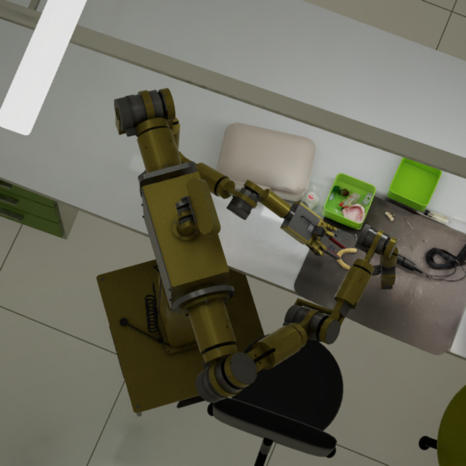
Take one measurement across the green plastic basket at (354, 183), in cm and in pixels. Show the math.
Real size ≈ 14.8 cm
Edges: (340, 223), (357, 179)
Apparent size = sqrt((357 - 340)^2 + (223 - 179)^2) = 47 px
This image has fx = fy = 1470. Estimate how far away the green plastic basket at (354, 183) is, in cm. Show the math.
Distance = focal length * real size / apparent size = 1470 * 14.8 / 47 = 462.9 cm
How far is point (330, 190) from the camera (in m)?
4.540
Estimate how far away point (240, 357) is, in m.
3.909
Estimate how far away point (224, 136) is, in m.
4.566
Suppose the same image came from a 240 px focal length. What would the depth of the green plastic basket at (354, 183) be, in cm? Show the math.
Distance = focal length * real size / apparent size = 240 * 14.8 / 47 = 75.6 cm
